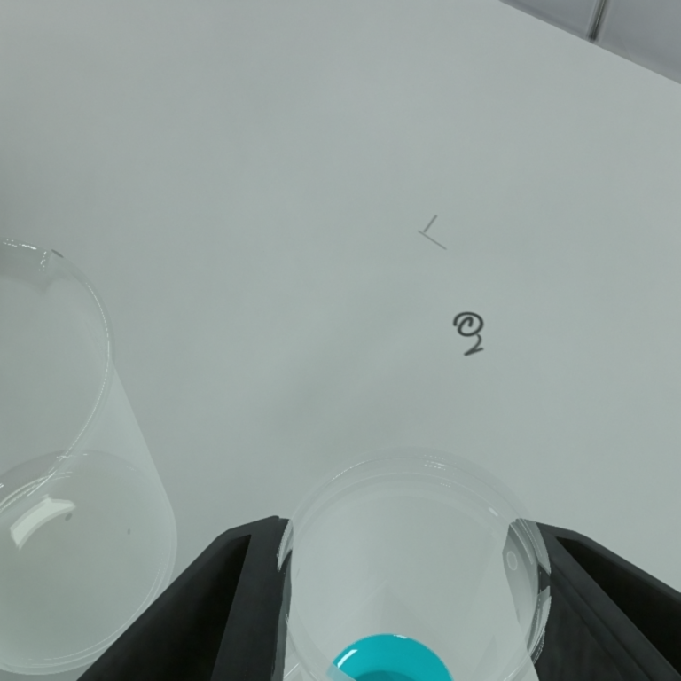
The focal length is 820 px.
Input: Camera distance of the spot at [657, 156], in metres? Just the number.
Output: 0.364
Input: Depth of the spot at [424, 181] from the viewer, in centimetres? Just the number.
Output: 35.4
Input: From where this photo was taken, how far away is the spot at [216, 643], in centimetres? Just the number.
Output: 9.7
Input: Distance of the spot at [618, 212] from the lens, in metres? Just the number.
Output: 0.344
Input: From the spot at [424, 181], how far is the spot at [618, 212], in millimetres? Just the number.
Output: 83
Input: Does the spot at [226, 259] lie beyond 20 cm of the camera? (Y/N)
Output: Y
